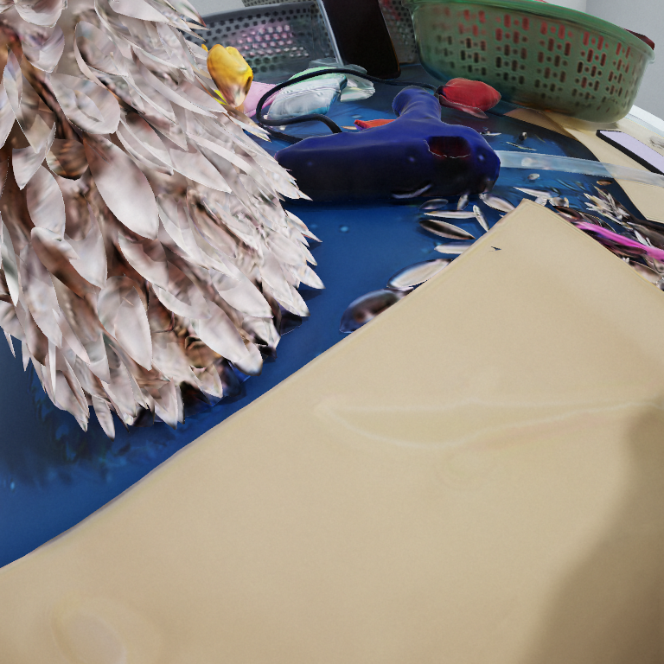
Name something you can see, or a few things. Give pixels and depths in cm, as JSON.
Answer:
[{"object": "blue glue gun", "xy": [436, 149], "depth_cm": 13.4}, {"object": "long pink plastic utensil", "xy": [659, 254], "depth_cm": 10.0}, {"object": "sunflower shell", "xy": [410, 274], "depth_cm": 11.0}, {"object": "black cable", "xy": [292, 140], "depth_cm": 19.3}, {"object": "cone-shaped tree decoration", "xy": [138, 224], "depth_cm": 5.4}]

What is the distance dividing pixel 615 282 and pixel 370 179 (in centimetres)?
10.5

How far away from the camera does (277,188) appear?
0.09 meters

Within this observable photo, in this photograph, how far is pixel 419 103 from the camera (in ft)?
0.54

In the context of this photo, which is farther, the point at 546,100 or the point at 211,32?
the point at 211,32

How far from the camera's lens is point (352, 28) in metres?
0.27

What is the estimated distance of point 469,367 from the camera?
0.280 feet

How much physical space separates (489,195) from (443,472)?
4.92 inches

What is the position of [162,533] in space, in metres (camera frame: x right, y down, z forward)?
(-0.040, 0.048, 0.064)

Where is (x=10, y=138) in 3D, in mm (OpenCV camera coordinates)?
(-59, -35, 35)

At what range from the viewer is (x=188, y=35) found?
0.23 metres

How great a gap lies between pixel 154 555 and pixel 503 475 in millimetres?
83

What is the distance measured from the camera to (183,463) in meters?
0.07

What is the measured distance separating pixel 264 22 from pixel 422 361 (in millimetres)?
405

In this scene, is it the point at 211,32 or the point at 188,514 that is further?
the point at 211,32

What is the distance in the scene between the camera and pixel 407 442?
75 mm

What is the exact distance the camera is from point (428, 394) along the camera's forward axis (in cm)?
8.2
